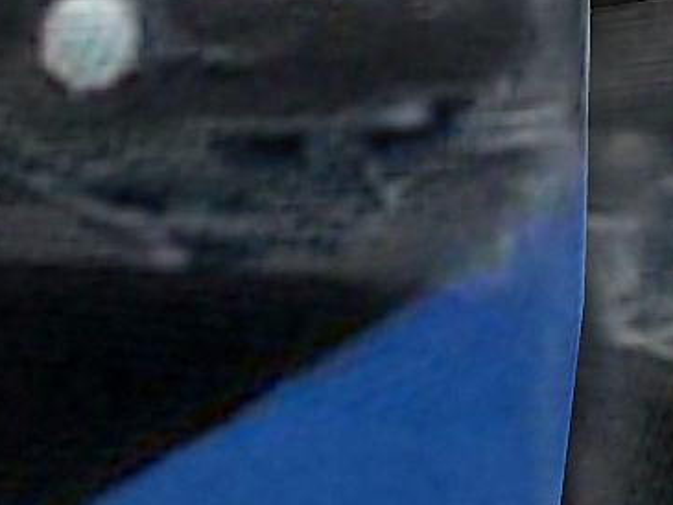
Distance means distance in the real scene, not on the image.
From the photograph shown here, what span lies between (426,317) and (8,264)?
0.044 m

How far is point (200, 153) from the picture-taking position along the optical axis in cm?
7.8

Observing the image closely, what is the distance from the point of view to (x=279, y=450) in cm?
8.8

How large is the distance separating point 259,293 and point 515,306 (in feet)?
0.090

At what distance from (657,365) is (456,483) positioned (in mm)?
28

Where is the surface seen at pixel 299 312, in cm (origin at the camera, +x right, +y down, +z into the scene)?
(-0.5, 0.6, 8.3)

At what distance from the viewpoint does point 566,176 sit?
0.089 metres

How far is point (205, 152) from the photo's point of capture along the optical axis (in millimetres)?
78

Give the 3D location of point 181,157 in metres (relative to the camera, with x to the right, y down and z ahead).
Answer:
(-0.016, -0.010, 0.077)

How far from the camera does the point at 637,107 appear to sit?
105 mm

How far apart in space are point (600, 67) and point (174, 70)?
56 millimetres

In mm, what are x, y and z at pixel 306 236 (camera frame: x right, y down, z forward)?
(-4, -2, 82)

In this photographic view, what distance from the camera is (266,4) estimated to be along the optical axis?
0.077 meters

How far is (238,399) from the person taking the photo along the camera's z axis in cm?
8.4

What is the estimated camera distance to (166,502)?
0.086 meters

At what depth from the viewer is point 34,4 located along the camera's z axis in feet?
0.234
